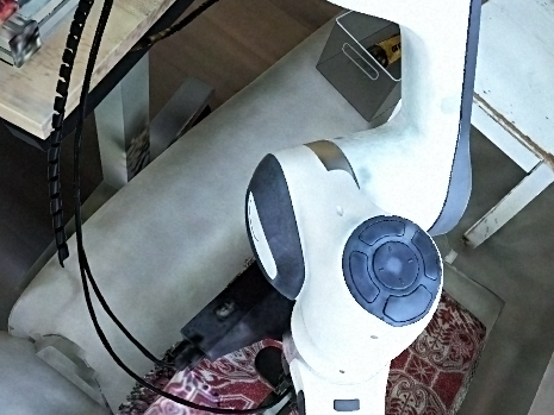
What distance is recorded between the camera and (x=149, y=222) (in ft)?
3.124

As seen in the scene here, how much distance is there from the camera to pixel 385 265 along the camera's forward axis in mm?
392

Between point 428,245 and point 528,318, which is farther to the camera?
point 528,318

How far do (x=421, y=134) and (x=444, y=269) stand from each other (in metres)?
0.561

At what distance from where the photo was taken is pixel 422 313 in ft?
1.295

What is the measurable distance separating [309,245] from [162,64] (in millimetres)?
1325

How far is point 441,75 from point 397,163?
7.8 centimetres

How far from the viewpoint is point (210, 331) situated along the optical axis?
537 millimetres

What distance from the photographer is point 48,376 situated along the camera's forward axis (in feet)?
2.928

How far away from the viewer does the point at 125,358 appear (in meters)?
0.901

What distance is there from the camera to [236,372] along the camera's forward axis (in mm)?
788

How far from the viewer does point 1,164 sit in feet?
4.769

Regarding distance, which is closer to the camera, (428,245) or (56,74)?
(428,245)

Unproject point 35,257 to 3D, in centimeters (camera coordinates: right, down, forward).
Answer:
(-49.7, 10.3, 136.7)

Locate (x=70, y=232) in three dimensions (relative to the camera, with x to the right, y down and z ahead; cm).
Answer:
(-40.0, 4.9, 128.5)

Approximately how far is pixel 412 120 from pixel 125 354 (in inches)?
23.31

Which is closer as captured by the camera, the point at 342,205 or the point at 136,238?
the point at 342,205
